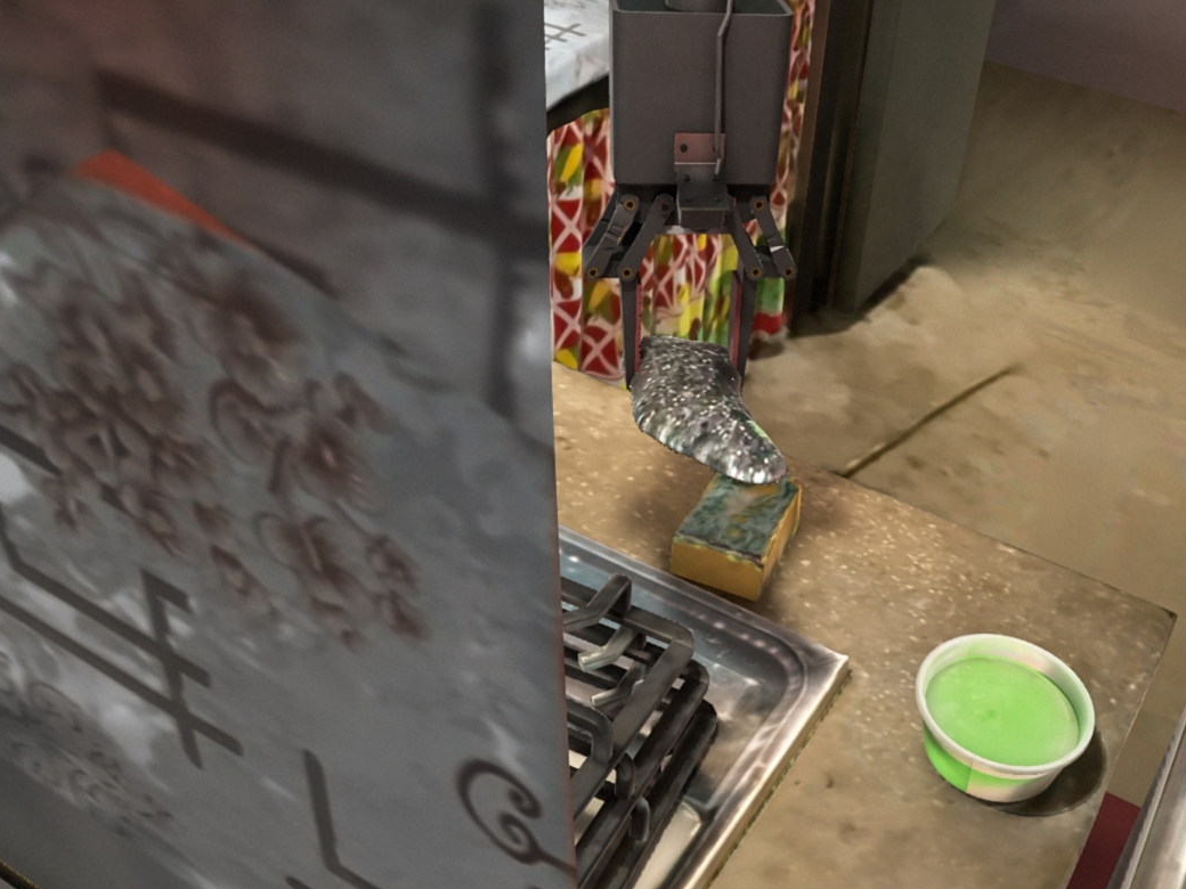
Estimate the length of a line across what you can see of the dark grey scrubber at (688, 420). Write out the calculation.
Physical size ≈ 6.0 cm
Opposite edges: (654, 438), (740, 394)
Size in the image = sqrt((740 - 654)^2 + (438 - 394)^2) = 97 px
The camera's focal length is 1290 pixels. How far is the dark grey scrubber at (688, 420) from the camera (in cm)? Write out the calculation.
Distance from the camera = focal length * physical size / size in the image = 1290 * 6.0 / 97 = 79.8 cm
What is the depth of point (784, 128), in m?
2.493
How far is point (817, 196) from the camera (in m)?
2.710
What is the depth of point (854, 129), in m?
2.661
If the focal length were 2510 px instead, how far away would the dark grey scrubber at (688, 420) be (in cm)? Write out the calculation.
Distance from the camera = focal length * physical size / size in the image = 2510 * 6.0 / 97 = 155.3 cm
